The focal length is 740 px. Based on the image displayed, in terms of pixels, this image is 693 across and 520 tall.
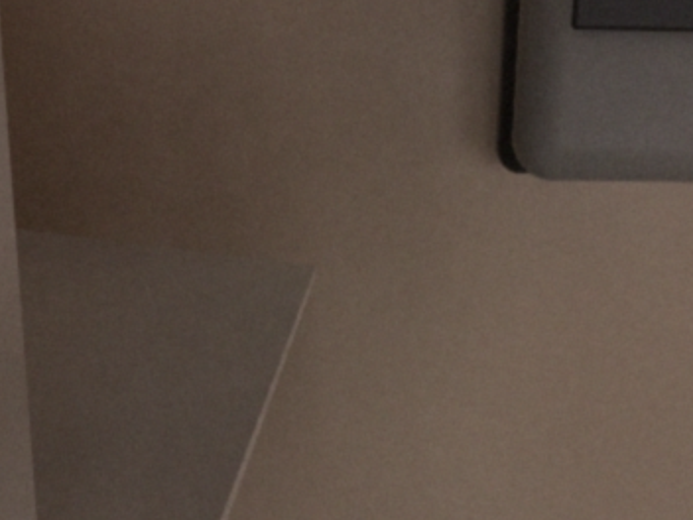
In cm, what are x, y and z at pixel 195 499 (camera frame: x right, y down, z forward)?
(-9.3, 15.1, 46.7)

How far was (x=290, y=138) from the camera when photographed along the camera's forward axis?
0.877 metres

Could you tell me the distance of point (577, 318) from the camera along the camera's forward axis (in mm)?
913

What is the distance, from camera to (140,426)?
1.783ft

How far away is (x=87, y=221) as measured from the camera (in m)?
0.929

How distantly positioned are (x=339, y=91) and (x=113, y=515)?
0.548 metres

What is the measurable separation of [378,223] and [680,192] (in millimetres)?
366

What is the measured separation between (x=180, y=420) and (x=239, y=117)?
1.395ft

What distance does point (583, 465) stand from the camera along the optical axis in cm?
97.8

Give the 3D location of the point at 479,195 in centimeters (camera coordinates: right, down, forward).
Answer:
(16.1, -7.6, 87.7)

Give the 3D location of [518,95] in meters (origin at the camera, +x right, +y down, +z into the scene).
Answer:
(0.162, -0.152, 0.682)

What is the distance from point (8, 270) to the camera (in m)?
0.166

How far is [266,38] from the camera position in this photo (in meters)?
0.847

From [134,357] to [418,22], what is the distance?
1.527 feet

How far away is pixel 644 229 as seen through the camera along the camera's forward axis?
87.1 centimetres

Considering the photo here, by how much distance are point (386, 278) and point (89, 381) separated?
412mm

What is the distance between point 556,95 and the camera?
650 mm
